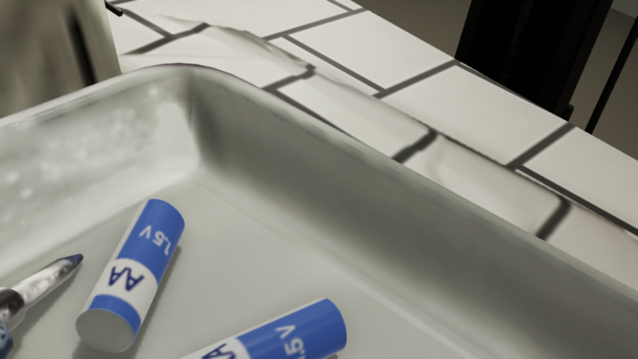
Find out if point [268, 229] is farther than 0.13 meters from the camera
=> yes
Find out if the blue battery located at [134, 288] is farther than 0.2 meters from the camera
=> no
Find out if point [483, 296] is farther than 0.08 meters from the camera
=> yes
